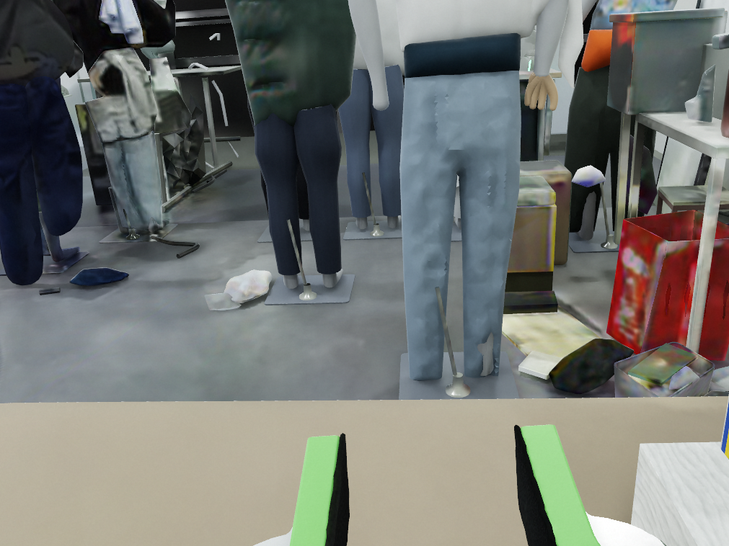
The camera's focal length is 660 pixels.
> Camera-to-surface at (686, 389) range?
1.84 m
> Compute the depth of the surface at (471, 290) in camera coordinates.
2.06 m
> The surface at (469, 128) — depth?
1.81 m
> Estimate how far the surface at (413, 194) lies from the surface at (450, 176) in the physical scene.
0.12 m
